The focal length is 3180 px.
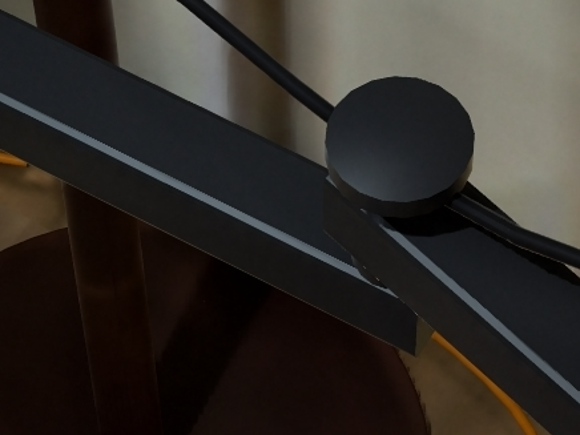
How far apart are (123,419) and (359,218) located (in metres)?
1.342

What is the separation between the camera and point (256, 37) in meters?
1.989

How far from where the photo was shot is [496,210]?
0.645 m

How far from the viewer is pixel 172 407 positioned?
209.6 centimetres

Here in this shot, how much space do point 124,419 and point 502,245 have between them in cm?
135.1

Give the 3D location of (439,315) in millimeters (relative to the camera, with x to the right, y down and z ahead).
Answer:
(30, 20, 647)

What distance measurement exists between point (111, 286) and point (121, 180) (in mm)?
1158

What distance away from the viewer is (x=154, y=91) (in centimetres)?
69.4

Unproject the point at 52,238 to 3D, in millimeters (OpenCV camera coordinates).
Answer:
(-161, 14, 2165)

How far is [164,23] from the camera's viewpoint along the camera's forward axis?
6.690 ft

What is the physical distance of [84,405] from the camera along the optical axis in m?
2.097

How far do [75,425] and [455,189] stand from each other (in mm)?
1474

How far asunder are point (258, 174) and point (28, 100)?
0.054 metres

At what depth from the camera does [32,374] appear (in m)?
2.109

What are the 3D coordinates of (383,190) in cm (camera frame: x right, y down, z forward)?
(1.9, -0.5, 62.8)

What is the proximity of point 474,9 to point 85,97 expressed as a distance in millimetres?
1147

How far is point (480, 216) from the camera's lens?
62.8 cm

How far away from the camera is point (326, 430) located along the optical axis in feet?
6.848
